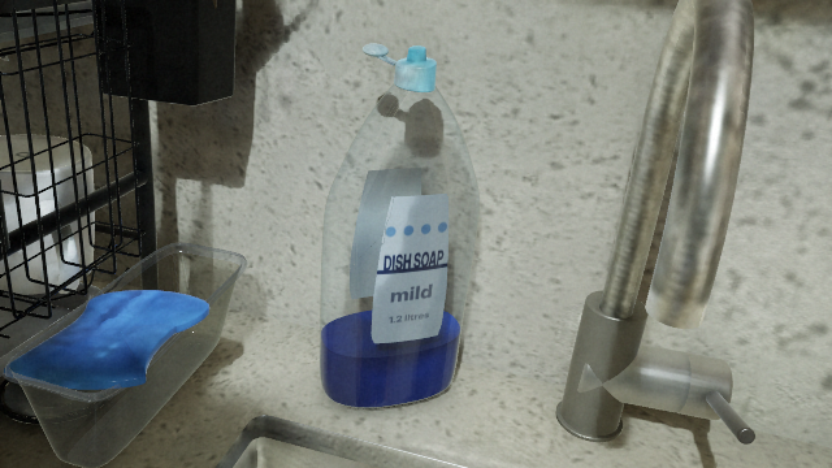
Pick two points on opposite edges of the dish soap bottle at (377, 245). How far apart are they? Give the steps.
Physical size ~ 11.9 cm
Edge pixels: (322, 242), (474, 251)
Apparent size = sqrt((474 - 322)**2 + (251 - 242)**2) = 152 px
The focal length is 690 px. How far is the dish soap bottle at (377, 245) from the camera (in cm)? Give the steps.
Distance = focal length * physical size / apparent size = 690 * 11.9 / 152 = 54.0 cm
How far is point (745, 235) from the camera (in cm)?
52.7
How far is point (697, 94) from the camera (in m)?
0.287
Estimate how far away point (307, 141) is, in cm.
58.8
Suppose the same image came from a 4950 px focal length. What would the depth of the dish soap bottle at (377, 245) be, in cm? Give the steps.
Distance = focal length * physical size / apparent size = 4950 * 11.9 / 152 = 387.5 cm
